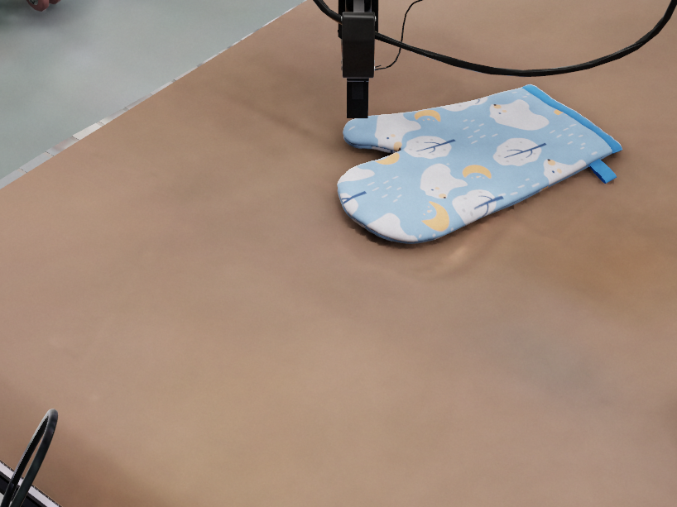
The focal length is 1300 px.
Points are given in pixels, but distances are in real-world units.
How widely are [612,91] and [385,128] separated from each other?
0.798 feet

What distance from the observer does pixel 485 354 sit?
102.6 centimetres

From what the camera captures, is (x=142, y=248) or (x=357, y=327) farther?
(x=142, y=248)

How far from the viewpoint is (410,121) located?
122.7cm

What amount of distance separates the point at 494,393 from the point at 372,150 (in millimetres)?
313

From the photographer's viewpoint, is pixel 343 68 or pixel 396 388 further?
pixel 343 68

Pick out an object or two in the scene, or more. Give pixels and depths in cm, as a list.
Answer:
- blue oven mitt (449, 145): 120.1 cm

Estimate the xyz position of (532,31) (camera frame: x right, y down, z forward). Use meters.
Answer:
(0.204, -0.233, 1.367)

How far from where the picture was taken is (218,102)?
1274 millimetres

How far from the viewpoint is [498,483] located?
93.3 centimetres

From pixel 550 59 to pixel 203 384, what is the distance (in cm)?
54.8

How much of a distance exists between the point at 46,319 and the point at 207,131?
274mm

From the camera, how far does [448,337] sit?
1.039 metres

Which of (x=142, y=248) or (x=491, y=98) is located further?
(x=491, y=98)

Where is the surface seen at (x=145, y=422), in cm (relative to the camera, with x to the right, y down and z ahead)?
(-14.5, 12.6, 97.4)

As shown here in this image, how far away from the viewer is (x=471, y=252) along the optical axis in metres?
1.113

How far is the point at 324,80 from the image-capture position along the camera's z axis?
130.1cm

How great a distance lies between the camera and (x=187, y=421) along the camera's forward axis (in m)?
0.975
